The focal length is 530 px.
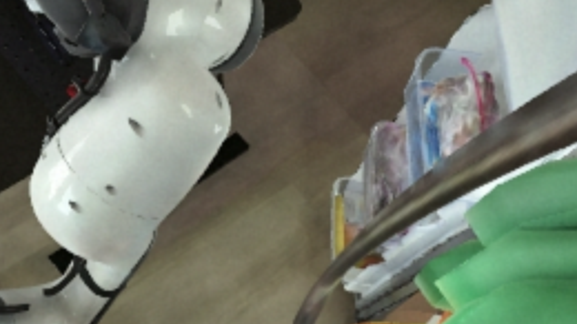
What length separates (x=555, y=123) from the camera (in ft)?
0.52

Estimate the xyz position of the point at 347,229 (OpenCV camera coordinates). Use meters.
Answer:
(0.156, 0.185, 1.383)

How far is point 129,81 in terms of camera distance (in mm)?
389

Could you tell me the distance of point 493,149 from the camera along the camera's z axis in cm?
18.4

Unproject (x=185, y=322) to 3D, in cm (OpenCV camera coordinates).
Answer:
(-27.5, 43.4, 138.0)

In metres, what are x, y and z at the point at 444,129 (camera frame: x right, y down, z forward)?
(0.257, -0.048, 0.871)

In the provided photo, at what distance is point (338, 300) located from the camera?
148.5 centimetres

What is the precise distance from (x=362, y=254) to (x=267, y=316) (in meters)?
1.19

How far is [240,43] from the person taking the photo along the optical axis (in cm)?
47.9

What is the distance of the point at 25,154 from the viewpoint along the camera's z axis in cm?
74.6

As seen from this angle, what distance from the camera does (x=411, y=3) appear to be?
6.780 ft

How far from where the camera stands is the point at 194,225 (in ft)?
4.95

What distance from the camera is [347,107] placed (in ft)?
5.88
